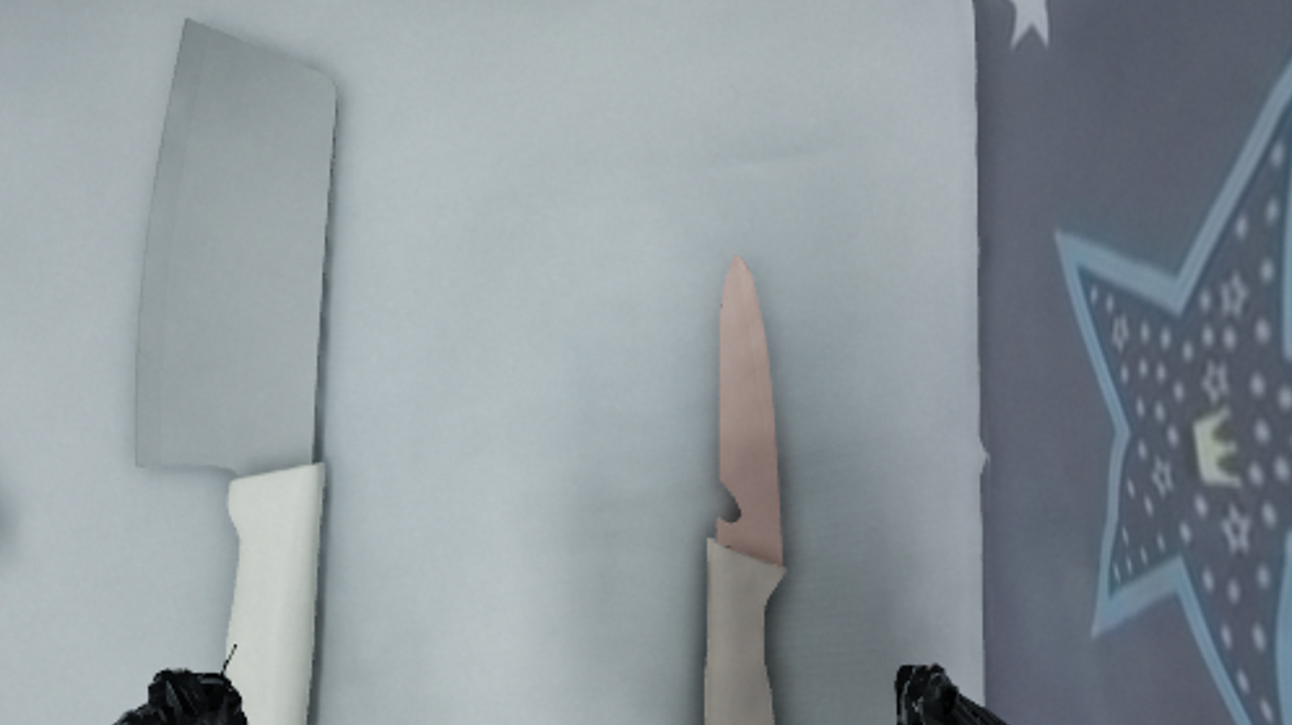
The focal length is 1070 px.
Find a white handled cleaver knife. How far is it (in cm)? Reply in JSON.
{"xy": [232, 255], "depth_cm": 37.2}
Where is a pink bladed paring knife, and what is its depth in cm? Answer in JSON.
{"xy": [739, 572], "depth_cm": 37.1}
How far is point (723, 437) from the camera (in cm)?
37.6
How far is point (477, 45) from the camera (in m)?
0.38
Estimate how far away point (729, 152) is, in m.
0.38
